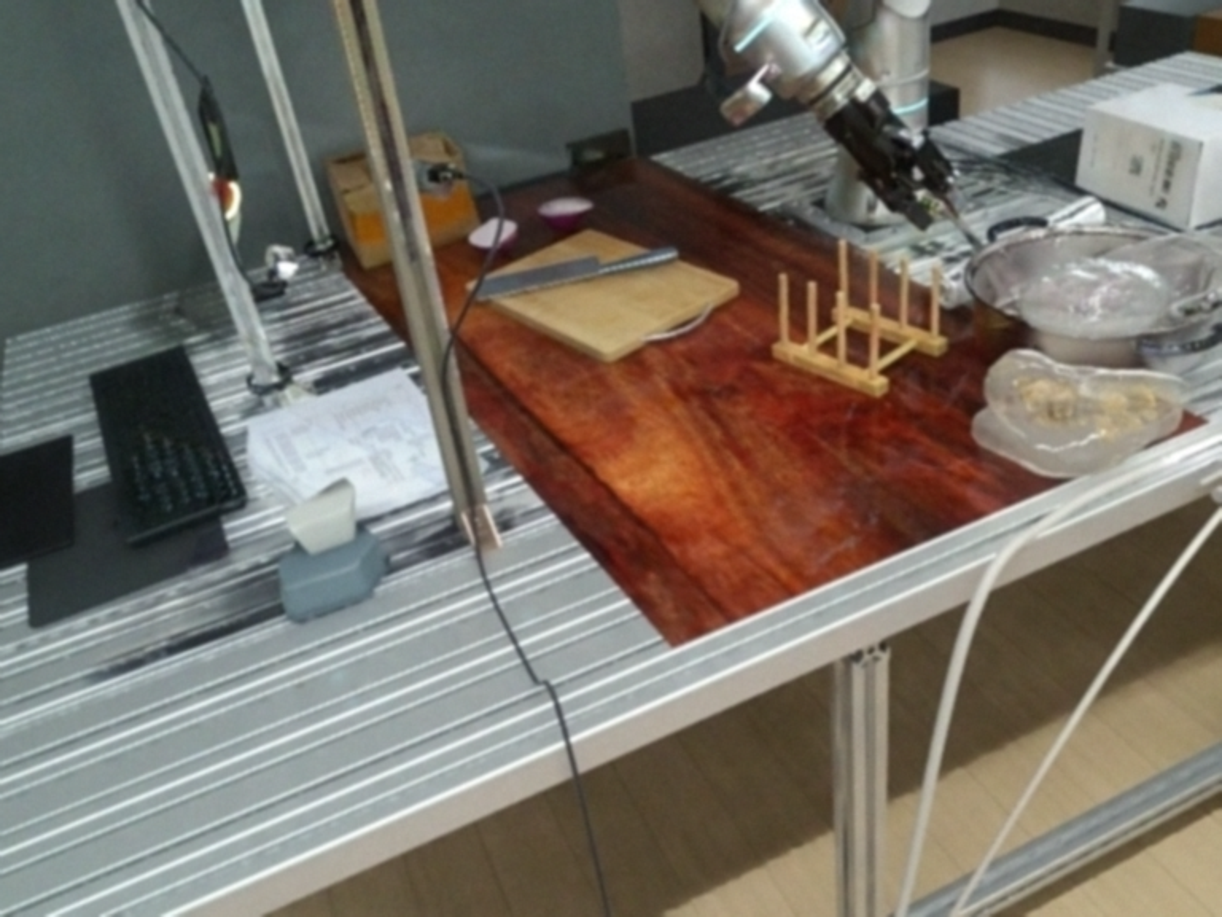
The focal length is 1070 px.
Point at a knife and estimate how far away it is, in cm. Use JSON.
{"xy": [543, 277], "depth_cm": 151.9}
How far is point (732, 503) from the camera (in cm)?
106.3
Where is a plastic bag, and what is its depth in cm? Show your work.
Pixel: (1058, 441)
Opposite edges: (989, 405), (1167, 435)
Apparent span = sqrt((1167 - 989)^2 + (435 - 405)^2) = 181 px
True span ≈ 16.8 cm
Distance from the camera = focal length * true span / apparent span = 1070 * 16.8 / 181 = 99.3 cm
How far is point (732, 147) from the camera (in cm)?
194.1
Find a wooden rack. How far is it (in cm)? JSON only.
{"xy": [799, 358], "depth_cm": 125.5}
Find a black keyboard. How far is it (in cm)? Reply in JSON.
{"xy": [147, 403], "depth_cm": 136.8}
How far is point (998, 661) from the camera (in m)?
1.83
